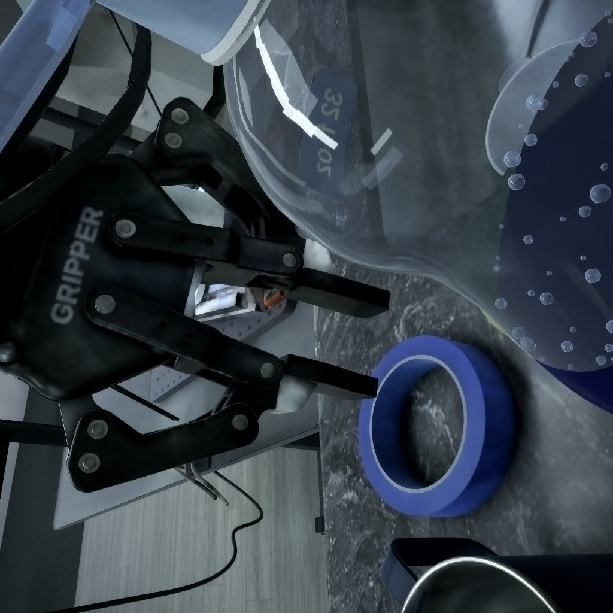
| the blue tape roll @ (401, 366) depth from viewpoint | 37 cm |
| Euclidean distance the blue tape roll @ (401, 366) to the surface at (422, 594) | 16 cm |
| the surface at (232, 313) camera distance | 77 cm |
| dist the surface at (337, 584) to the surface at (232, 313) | 42 cm |
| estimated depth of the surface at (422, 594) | 23 cm |
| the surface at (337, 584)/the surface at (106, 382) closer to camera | the surface at (106, 382) |
